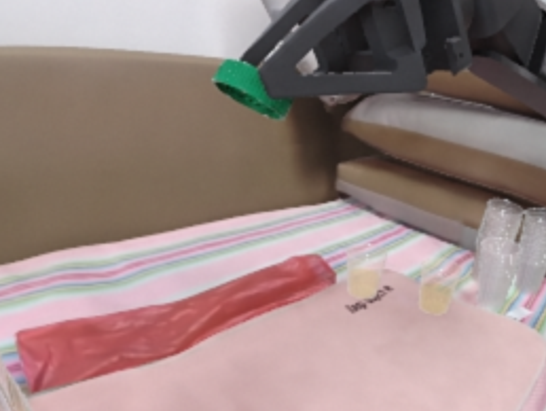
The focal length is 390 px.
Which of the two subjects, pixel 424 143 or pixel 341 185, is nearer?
pixel 424 143

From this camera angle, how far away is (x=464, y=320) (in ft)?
1.697

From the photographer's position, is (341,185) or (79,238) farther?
(341,185)

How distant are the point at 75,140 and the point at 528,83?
710 mm

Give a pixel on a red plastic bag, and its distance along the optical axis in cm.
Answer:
(125, 335), 45.8 cm

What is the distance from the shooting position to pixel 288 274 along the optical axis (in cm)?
61.2

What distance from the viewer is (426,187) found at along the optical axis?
84.3cm

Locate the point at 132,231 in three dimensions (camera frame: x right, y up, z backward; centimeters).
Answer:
(-28.2, -5.5, -74.8)

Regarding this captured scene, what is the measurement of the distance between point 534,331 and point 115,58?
88.1cm

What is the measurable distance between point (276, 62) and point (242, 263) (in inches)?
21.78

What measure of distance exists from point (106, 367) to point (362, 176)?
2.442 ft

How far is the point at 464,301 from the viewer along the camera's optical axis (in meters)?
0.575

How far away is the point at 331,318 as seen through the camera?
54.6 cm

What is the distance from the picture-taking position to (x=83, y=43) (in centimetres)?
82.2

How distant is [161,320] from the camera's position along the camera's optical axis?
496 mm

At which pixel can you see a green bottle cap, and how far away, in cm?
[235, 79], 16.3 cm

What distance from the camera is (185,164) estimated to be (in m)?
0.816

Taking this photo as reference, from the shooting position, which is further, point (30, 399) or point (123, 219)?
point (123, 219)

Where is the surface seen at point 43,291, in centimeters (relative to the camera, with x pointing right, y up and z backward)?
(-35.6, -13.3, -52.4)
